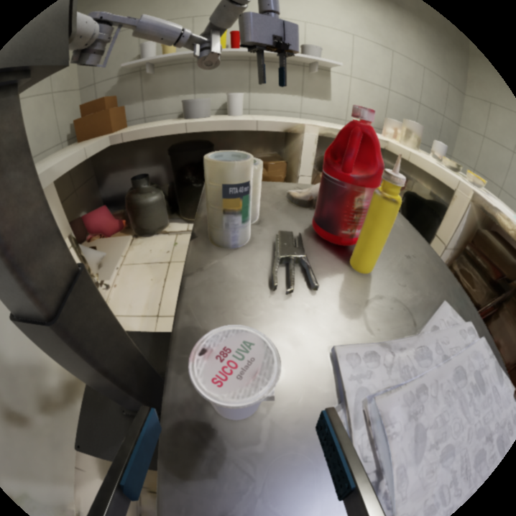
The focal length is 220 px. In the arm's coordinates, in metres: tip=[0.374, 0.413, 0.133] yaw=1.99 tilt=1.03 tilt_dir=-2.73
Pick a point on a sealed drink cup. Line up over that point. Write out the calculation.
Sealed drink cup: pixel (241, 381)
Going straight down, the gripper lands at: (238, 439)
Error right in the picture ~ 0.003 m
Error up in the picture ~ 0.039 m
Picture right, in the arm's axes = (cos(yaw), sin(yaw)) = (cos(1.99), sin(1.99)) = (-0.407, 0.913)
Picture up, in the arm's axes = (-sin(yaw), cos(yaw)) = (-0.913, -0.407)
Move = error right * picture right + error up * picture up = 0.003 * (-0.407, 0.913) + 0.039 * (-0.913, -0.407) = (-0.037, -0.013) m
Target = tip + move = (0.374, 0.413) + (-0.037, -0.013) = (0.337, 0.400) m
Length of the move = sqrt((-0.037)**2 + (-0.013)**2) = 0.039 m
Lined up before the move (within 0.02 m)? 0.039 >= 0.02, so no
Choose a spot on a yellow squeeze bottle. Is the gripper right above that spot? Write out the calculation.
Yellow squeeze bottle: pixel (363, 249)
Going straight down, the gripper lands at: (238, 439)
Error right in the picture ~ 0.235 m
Error up in the picture ~ 0.282 m
Picture right, in the arm's axes = (cos(yaw), sin(yaw)) = (cos(1.99), sin(1.99)) = (-0.407, 0.913)
Picture up, in the arm's axes = (-sin(yaw), cos(yaw)) = (-0.913, -0.407)
Move = error right * picture right + error up * picture up = 0.235 * (-0.407, 0.913) + 0.282 * (-0.913, -0.407) = (-0.353, 0.100) m
Target = tip + move = (0.374, 0.413) + (-0.353, 0.100) = (0.021, 0.513) m
Length of the move = sqrt((-0.353)**2 + 0.100**2) = 0.367 m
Lined up (within 0.02 m)? 0.367 >= 0.02, so no
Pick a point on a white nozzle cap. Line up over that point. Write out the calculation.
White nozzle cap: pixel (397, 180)
Going straight down, the gripper lands at: (238, 439)
Error right in the picture ~ 0.250 m
Error up in the picture ~ 0.277 m
Picture right, in the arm's axes = (cos(yaw), sin(yaw)) = (cos(1.99), sin(1.99)) = (-0.407, 0.913)
Picture up, in the arm's axes = (-sin(yaw), cos(yaw)) = (-0.913, -0.407)
Move = error right * picture right + error up * picture up = 0.250 * (-0.407, 0.913) + 0.277 * (-0.913, -0.407) = (-0.355, 0.116) m
Target = tip + move = (0.374, 0.413) + (-0.355, 0.116) = (0.019, 0.529) m
Length of the move = sqrt((-0.355)**2 + 0.116**2) = 0.373 m
Lined up before the move (within 0.02 m)? 0.373 >= 0.02, so no
